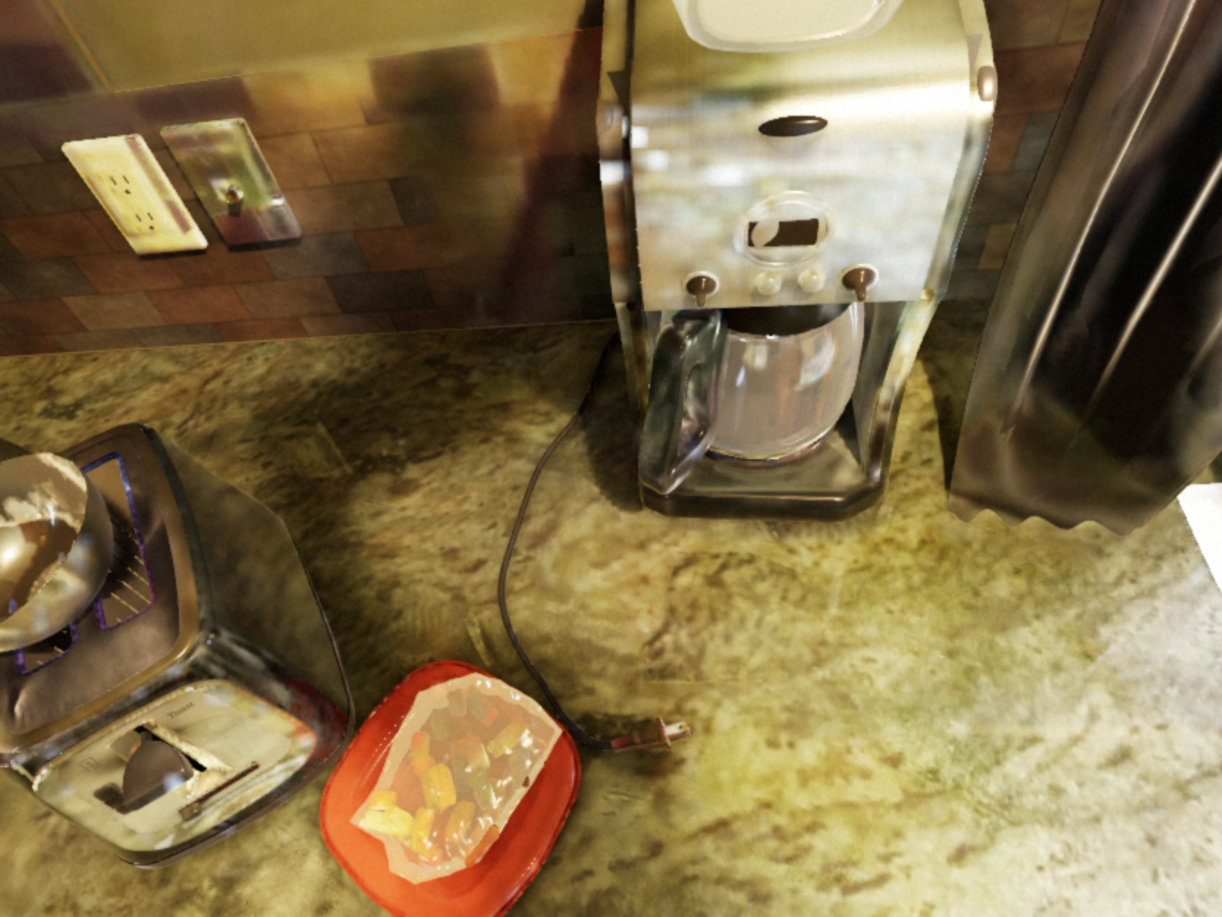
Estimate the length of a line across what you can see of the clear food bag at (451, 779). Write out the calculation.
Real span ≈ 9.6 cm
Edge pixels: (391, 746), (512, 812)
Apparent span = √((512 − 391)² + (812 − 746)²) = 138 px
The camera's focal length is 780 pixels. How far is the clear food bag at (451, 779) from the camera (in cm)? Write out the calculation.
Distance = focal length × real span / apparent span = 780 × 9.6 / 138 = 54.3 cm
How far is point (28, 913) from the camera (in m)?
0.54
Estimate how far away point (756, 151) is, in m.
0.38
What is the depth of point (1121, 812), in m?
0.47
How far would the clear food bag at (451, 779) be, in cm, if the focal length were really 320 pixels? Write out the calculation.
Distance = focal length × real span / apparent span = 320 × 9.6 / 138 = 22.3 cm
